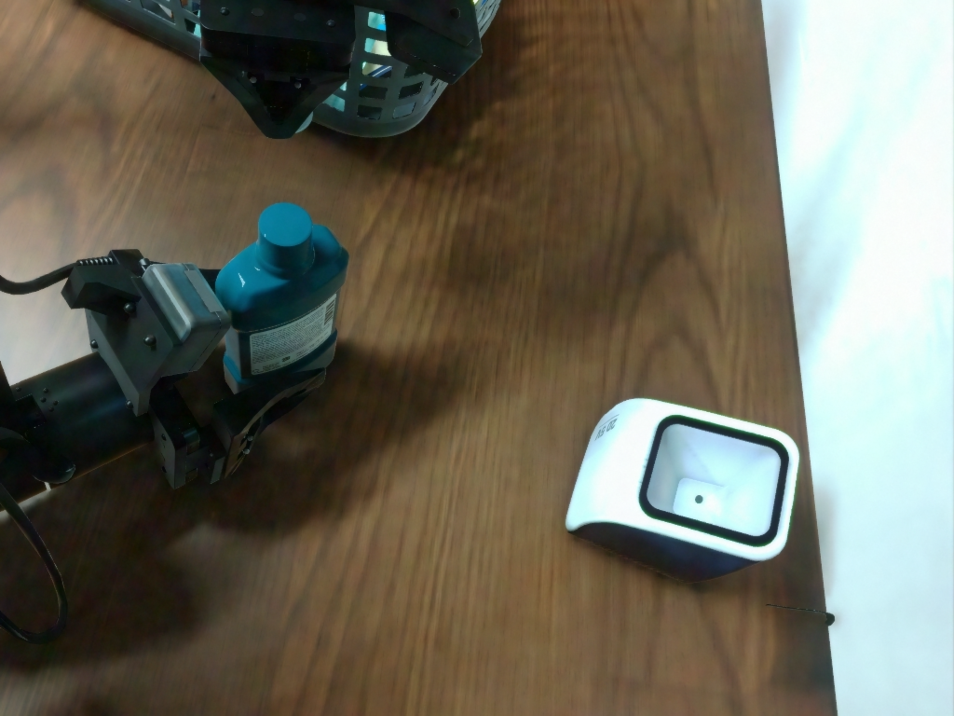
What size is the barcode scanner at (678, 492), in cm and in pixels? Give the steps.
Real size ≈ 13.2 cm
Edges: (580, 468), (789, 521)
Size in pixels = √((789 − 580)² + (521 − 468)²) = 216 px
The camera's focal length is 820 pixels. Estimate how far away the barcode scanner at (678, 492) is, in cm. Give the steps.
Depth = focal length × real size / size in pixels = 820 × 13.2 / 216 = 50.1 cm
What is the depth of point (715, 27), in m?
0.807
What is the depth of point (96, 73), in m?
0.619
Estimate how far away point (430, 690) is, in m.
0.477
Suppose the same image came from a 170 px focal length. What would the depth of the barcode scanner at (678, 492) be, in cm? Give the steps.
Depth = focal length × real size / size in pixels = 170 × 13.2 / 216 = 10.4 cm
